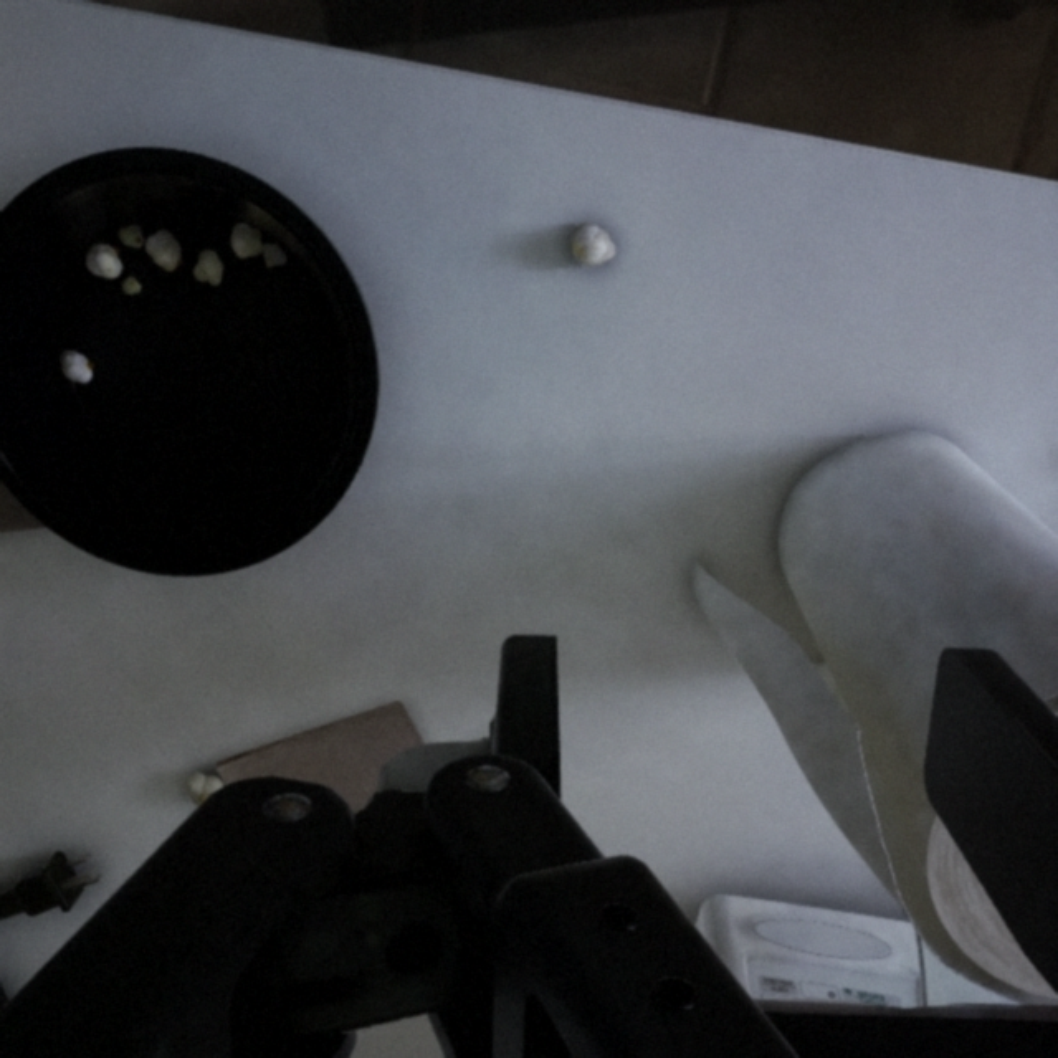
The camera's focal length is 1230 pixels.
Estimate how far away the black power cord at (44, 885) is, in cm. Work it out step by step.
Physical size ≈ 2.8 cm
Edge pixels: (33, 869), (63, 912)
Size in pixels = sqrt((63 - 33)^2 + (912 - 869)^2) = 52 px
Distance from the camera = focal length * physical size / size in pixels = 1230 * 2.8 / 52 = 66.2 cm
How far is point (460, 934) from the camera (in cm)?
11.5
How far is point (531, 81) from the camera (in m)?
1.237
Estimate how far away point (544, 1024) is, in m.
0.093
